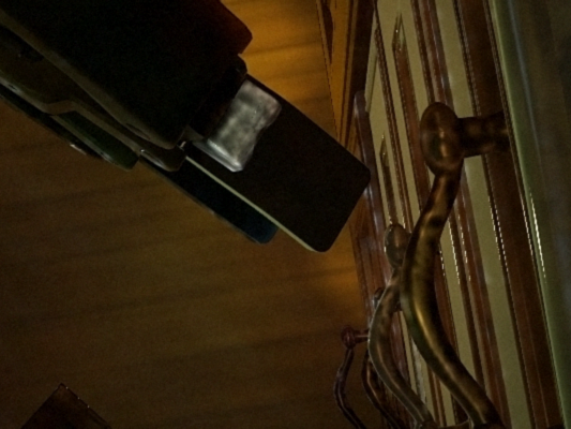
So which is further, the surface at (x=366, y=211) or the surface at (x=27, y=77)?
the surface at (x=366, y=211)
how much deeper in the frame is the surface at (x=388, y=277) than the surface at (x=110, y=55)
about 0.509 metres
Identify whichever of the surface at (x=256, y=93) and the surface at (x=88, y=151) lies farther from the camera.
the surface at (x=88, y=151)
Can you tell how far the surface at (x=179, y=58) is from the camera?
about 0.200 metres
